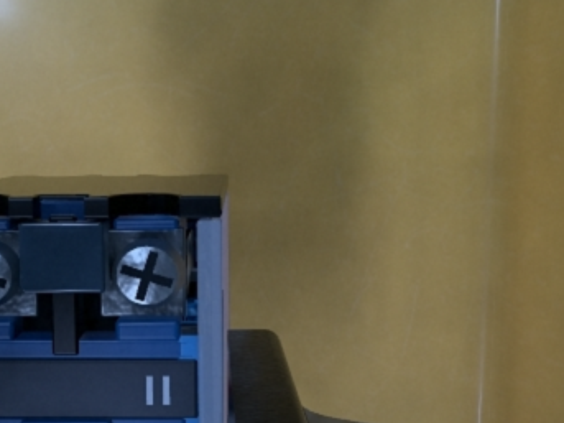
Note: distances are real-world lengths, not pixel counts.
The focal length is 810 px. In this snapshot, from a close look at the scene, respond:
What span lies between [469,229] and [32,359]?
0.116 m

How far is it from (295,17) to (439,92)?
3.3 cm

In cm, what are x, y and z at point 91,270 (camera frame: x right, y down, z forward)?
(-1.7, 0.5, 7.0)

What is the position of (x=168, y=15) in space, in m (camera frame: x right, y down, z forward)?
(-0.022, -0.039, 0.160)

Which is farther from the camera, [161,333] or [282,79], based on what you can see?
[282,79]

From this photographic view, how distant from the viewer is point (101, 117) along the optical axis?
0.161 meters

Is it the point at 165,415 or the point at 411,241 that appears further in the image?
the point at 411,241

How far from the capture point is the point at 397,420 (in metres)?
0.173

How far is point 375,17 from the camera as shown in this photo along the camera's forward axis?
16.4 cm

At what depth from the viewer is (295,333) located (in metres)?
0.169

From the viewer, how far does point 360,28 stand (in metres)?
0.164

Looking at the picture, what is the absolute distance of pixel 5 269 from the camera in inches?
2.75

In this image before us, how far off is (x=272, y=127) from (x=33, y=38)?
0.051m

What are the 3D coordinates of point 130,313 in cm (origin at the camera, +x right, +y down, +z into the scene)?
(-1.4, 0.9, 7.3)

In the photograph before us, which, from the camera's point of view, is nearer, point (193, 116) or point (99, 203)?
point (99, 203)

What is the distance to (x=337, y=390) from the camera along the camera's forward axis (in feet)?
0.560

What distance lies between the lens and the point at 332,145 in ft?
0.543

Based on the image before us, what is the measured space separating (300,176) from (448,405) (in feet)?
0.187

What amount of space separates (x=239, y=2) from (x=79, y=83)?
1.39 inches

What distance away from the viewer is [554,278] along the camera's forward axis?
0.155m

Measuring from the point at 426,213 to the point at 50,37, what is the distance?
8.3 centimetres
